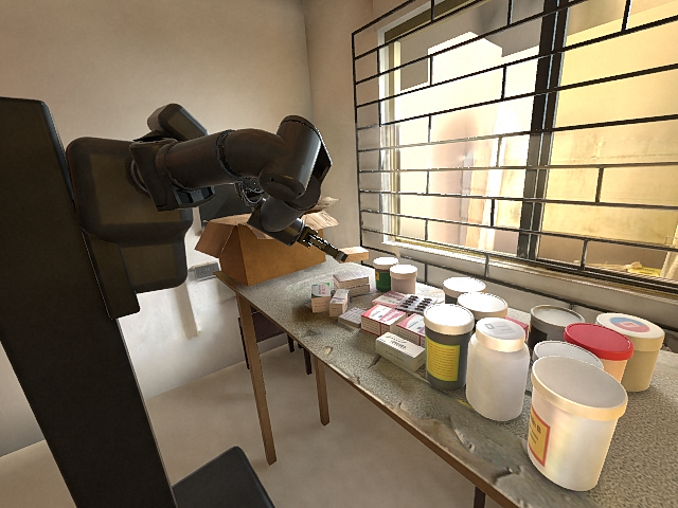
what depth is the red-lidded tub at (603,344) at
Answer in centimetres. Reply in plain English.
=> The estimated depth of the red-lidded tub at (603,344) from the camera is 40.1cm.
Kindly provide the distance between the red-lidded tub at (603,344) and the spot at (332,324). Answer in centimetres. Reply in plain English.
=> Measured in 3D, the distance from the red-lidded tub at (603,344) to the spot at (332,324) is 54.7cm.
Give me the range from the camera to the red white box at (384,319). Answer in centimetres. Reply in plain English.
=> From where the picture was taken, the red white box at (384,319) is about 66.6cm away.
